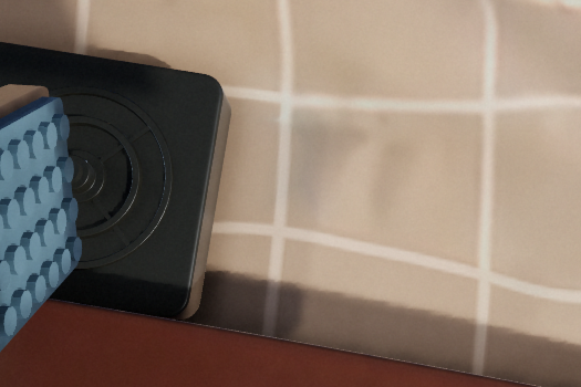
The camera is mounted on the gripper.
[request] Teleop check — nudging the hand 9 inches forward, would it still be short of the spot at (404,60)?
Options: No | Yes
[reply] No
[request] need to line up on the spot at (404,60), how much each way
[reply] 0.3 inches to the right, 0.1 inches up.
